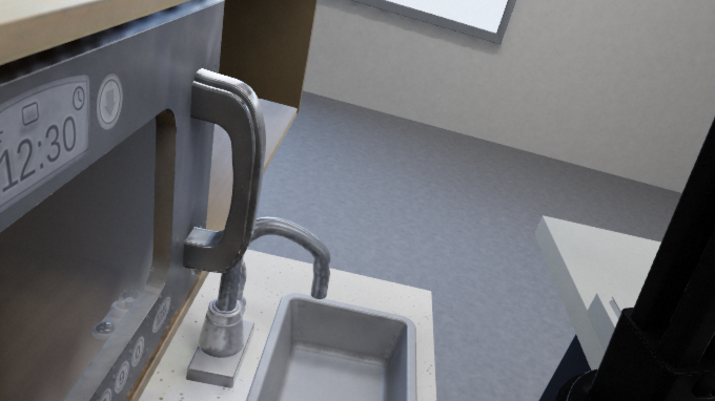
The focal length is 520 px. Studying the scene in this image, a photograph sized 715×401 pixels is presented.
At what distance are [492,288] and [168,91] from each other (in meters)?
1.86

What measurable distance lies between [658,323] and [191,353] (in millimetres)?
545

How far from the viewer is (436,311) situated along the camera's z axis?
1739 mm

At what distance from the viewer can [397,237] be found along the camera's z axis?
2.12 meters

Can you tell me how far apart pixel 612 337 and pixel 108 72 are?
16.5 cm

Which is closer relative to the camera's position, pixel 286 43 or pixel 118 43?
pixel 118 43

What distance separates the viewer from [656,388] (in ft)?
0.39

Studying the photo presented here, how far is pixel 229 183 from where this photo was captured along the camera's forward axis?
45.6 centimetres

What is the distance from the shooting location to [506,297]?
74.96 inches

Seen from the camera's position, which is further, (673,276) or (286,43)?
(286,43)

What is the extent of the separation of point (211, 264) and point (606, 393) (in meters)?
0.21

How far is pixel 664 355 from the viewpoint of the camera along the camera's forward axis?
0.12 metres

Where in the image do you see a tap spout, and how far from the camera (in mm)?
[272, 223], 514 mm

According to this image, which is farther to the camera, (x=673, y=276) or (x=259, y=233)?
(x=259, y=233)

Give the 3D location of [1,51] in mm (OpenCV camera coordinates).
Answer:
(-70, -28, 113)

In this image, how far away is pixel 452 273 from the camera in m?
1.97

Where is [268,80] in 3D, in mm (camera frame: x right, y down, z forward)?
(-103, -140, 656)

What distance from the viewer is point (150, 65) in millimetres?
198
